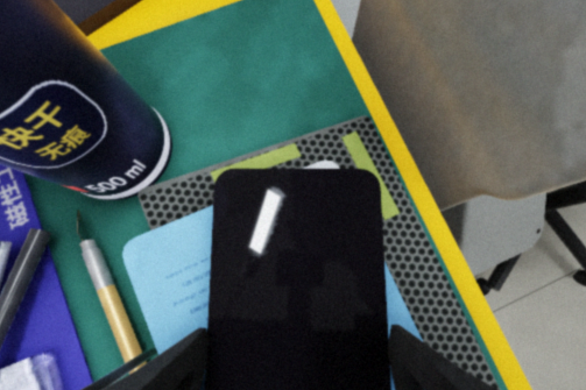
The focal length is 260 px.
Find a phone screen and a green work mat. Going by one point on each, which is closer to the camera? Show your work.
Phone screen: pixel (319, 279), depth ≈ 11.1 cm
Green work mat: pixel (289, 86), depth ≈ 16.5 cm
Comparison: 11.1 < 16.5
Closer to the camera: phone screen
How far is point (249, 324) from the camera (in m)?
0.108
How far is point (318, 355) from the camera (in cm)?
10.7
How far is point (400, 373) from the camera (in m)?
0.094
